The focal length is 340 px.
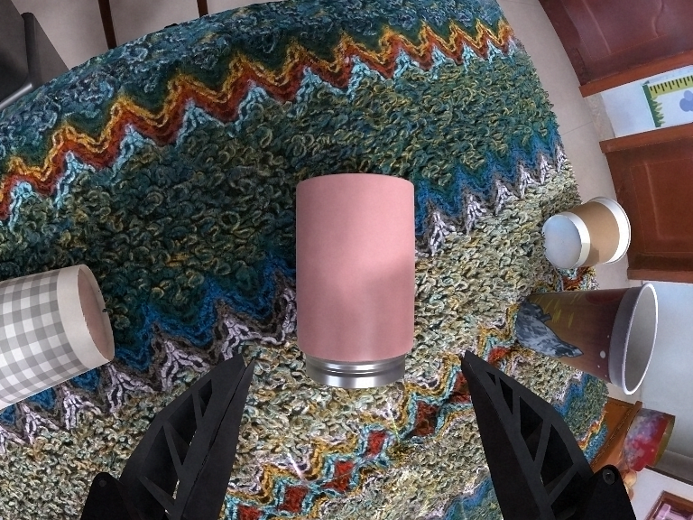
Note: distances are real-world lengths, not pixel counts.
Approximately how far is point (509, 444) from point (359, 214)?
0.375ft

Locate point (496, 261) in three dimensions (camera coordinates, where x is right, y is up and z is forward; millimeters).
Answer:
(130, -1, 271)

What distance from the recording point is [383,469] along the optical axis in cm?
23.0

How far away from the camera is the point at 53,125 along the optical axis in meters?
0.147

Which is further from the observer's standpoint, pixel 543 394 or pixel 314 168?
pixel 543 394

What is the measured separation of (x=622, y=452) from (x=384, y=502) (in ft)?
4.794

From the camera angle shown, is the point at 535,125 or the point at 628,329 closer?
the point at 628,329

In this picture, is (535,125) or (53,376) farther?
(535,125)

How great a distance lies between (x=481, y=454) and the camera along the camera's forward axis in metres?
0.280

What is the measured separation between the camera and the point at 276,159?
0.205m

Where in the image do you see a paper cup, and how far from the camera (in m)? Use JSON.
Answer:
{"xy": [592, 245], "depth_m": 0.254}

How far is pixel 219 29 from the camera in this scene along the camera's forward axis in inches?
7.32

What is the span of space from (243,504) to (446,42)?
0.421m

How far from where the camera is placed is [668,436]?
2.657ft

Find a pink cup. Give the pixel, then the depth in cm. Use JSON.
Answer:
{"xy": [371, 306], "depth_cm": 15.7}

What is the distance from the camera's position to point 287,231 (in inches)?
8.21

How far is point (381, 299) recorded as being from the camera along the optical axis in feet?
0.520

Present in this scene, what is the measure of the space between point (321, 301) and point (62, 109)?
20.8cm

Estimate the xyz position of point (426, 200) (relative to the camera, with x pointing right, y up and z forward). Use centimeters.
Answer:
(6.1, 4.5, 24.8)
